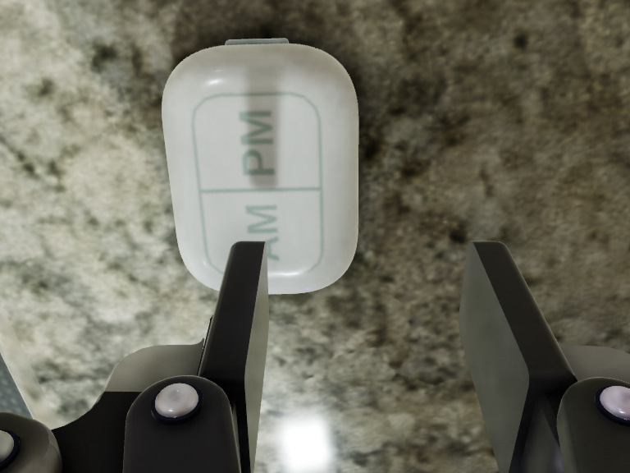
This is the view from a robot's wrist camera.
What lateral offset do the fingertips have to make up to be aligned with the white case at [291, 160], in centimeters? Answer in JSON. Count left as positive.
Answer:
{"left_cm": 1.5}
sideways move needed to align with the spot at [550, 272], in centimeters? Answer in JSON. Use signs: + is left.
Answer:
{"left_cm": -5.5}
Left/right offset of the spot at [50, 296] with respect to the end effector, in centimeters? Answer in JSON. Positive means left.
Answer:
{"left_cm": 8.6}
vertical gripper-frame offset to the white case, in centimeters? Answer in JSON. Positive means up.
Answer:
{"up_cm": 1.6}
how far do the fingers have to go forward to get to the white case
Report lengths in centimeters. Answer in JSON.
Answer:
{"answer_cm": 2.4}
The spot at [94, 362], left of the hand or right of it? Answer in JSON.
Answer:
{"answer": "left"}
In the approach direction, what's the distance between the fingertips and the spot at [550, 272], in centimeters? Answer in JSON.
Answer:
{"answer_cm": 4.1}
